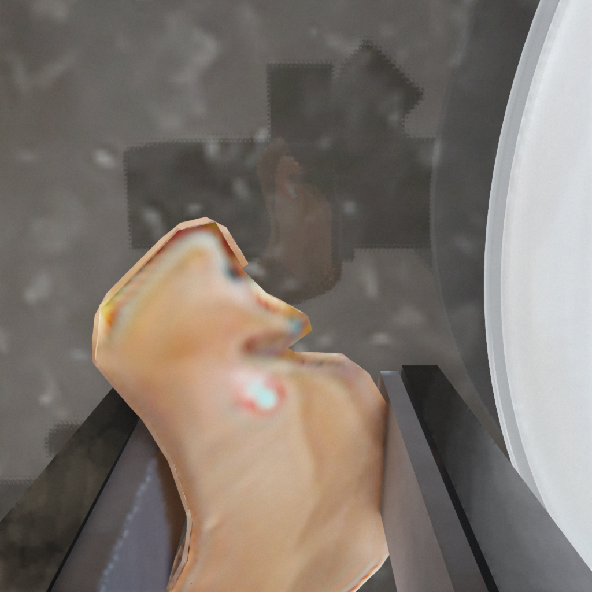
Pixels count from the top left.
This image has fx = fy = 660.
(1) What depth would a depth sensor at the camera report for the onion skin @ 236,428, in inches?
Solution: That's 2.3 in.
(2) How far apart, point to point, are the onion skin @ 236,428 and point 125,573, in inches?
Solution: Looks like 0.6 in.
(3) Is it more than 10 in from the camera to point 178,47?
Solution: No
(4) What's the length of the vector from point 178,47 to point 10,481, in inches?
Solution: approx 4.1 in
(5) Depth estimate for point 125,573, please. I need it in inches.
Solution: About 1.8 in from the camera.
